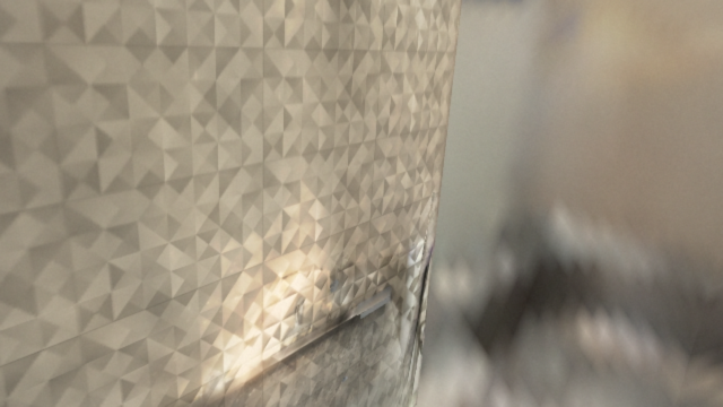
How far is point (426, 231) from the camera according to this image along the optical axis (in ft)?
8.470

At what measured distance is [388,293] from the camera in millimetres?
2408

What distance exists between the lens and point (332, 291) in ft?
6.731

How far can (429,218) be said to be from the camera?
2.574 metres

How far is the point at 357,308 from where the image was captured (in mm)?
2229
